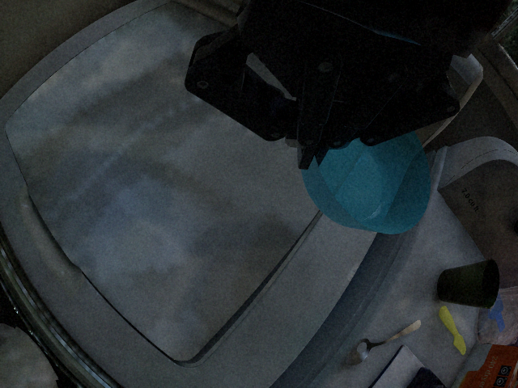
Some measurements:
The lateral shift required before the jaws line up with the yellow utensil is 281 mm to the right.
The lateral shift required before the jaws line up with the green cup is 273 mm to the right.
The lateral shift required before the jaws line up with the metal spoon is 92 mm to the right.
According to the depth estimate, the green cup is 235 mm from the camera.
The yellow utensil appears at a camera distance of 280 mm.
